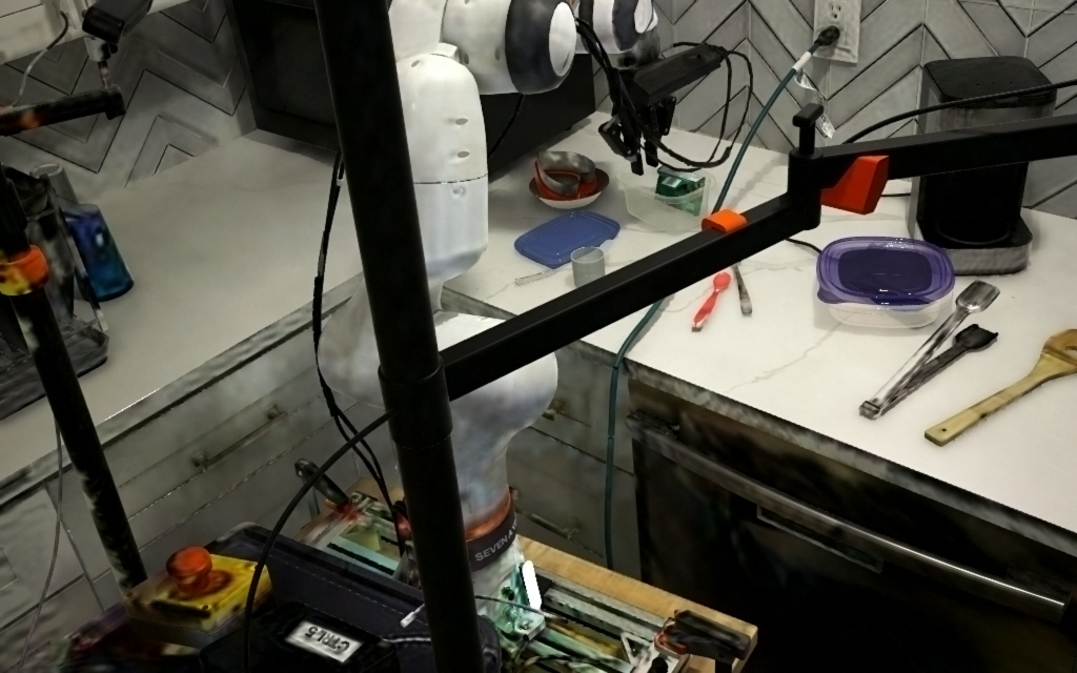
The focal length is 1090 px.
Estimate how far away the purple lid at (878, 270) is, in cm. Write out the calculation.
Actual size ≈ 17.2 cm
Endpoints: (816, 270), (953, 270)
Size in pixels = 953 - 816 = 137 px
Distance from the camera = focal length * actual size / size in pixels = 1090 * 17.2 / 137 = 136.8 cm
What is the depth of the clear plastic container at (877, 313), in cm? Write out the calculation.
Actual size ≈ 13.8 cm
Endpoints: (834, 318), (947, 307)
Size in pixels = sqrt((947 - 834)^2 + (318 - 307)^2) = 114 px
Distance from the camera = focal length * actual size / size in pixels = 1090 * 13.8 / 114 = 131.9 cm
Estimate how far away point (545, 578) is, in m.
1.30
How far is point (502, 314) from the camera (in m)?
1.54
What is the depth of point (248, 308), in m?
1.61
